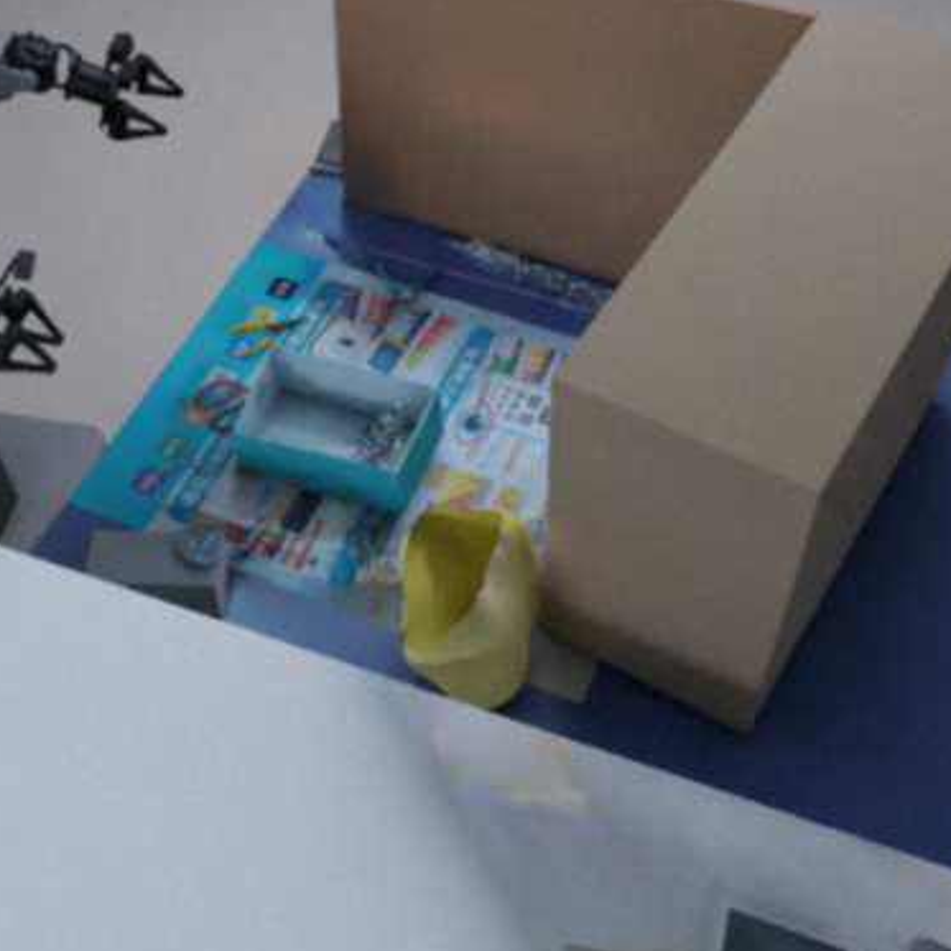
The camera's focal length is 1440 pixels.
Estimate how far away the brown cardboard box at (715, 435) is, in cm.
182.2
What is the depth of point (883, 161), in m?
1.698
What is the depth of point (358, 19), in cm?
224.8
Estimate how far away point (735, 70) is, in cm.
199.0
